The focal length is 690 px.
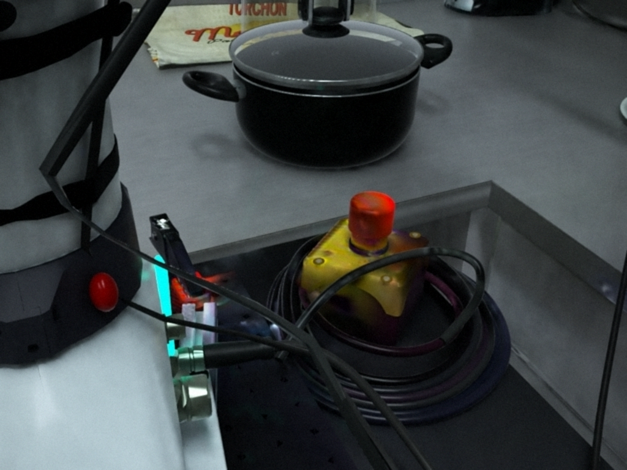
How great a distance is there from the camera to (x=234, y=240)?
0.734 metres

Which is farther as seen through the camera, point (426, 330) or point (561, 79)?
point (561, 79)

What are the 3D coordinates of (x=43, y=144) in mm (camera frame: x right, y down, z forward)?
(-105, -35, 269)

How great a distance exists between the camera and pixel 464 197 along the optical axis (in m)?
0.849

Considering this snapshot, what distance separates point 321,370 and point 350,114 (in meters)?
0.523

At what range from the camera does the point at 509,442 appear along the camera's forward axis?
1.527 feet

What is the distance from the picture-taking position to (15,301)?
0.281 metres

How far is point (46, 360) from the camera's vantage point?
0.297 metres

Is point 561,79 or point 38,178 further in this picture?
point 561,79

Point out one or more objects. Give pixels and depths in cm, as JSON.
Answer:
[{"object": "glass lid", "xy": [299, 55], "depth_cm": 81.5}]

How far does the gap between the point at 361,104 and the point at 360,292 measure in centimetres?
34.3

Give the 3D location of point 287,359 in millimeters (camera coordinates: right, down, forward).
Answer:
(-19, 92, 510)

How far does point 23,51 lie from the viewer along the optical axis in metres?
0.239

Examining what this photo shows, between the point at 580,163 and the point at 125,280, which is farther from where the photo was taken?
the point at 580,163

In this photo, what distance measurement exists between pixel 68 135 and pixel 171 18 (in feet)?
3.950

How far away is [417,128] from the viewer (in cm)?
98.1

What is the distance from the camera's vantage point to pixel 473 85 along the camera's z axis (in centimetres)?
112.4

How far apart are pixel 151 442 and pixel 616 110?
953 mm
